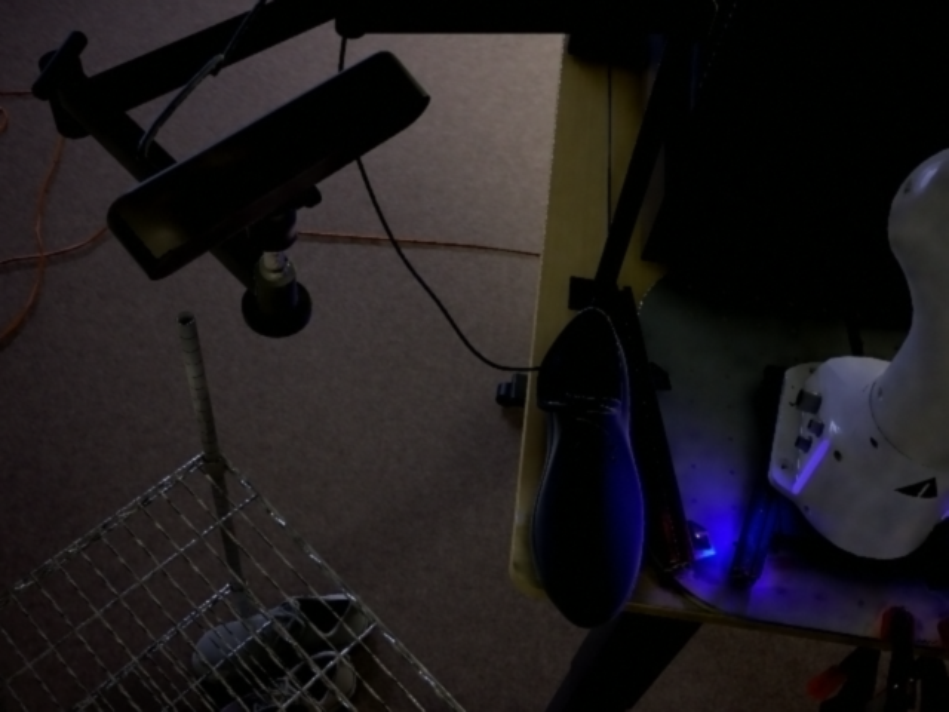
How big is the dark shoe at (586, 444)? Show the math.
Real size ≈ 30.9 cm
Endpoints: (586, 308), (586, 628)
Size in the image = 628 − 308 = 320 px
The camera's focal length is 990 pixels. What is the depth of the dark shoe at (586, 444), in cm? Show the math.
Distance from the camera = focal length × real size ÷ size in the image = 990 × 30.9 ÷ 320 = 95.6 cm
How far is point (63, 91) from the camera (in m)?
0.629
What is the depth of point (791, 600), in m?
0.936
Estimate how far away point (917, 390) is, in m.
0.800
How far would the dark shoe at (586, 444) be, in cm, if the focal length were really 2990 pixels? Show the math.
Distance from the camera = focal length × real size ÷ size in the image = 2990 × 30.9 ÷ 320 = 288.7 cm
